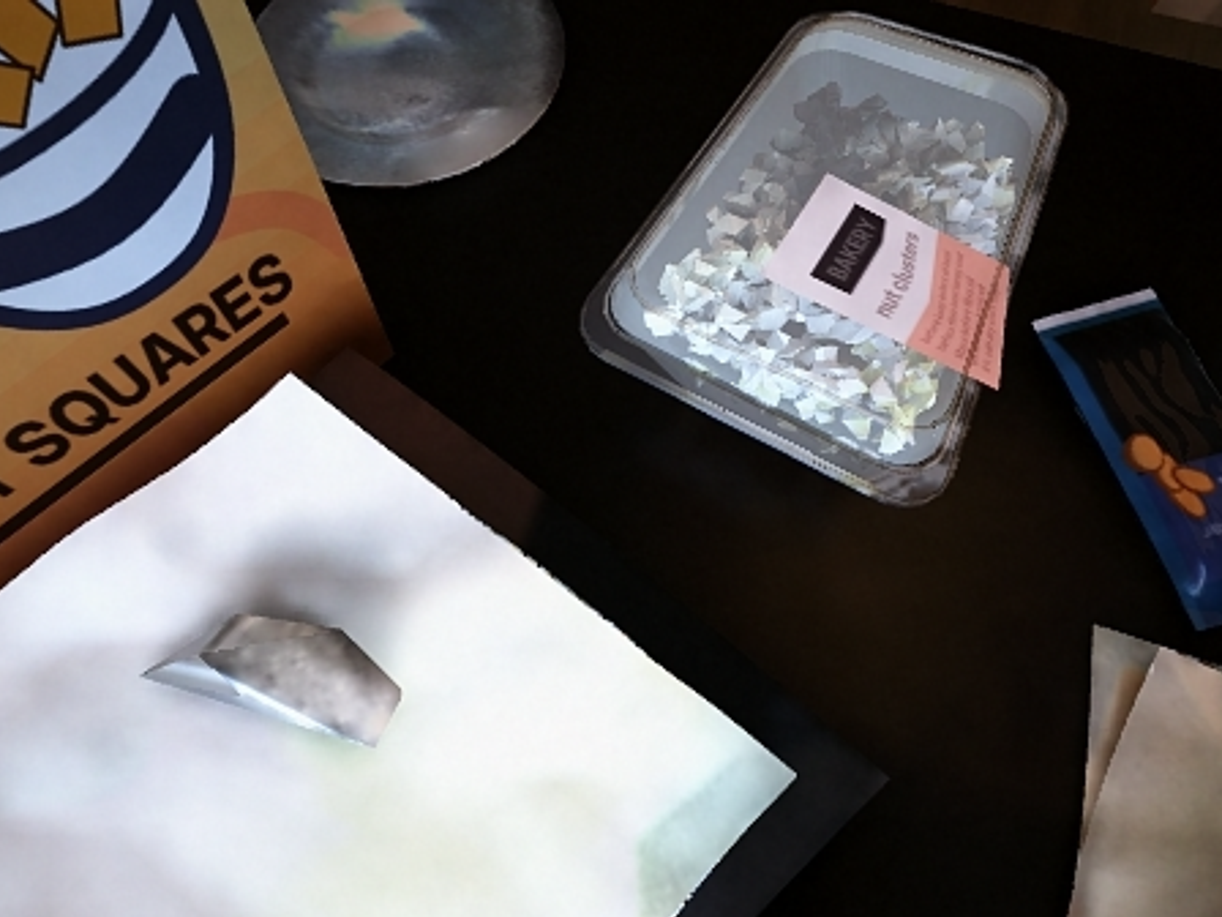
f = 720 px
I'd like to know the width of the clear plastic snack container near (x=926, y=189).
~120 mm
Quick check: how far is the blue snack packet near (x=1163, y=421) from the clear plastic snack container near (x=926, y=189)?
~133 mm
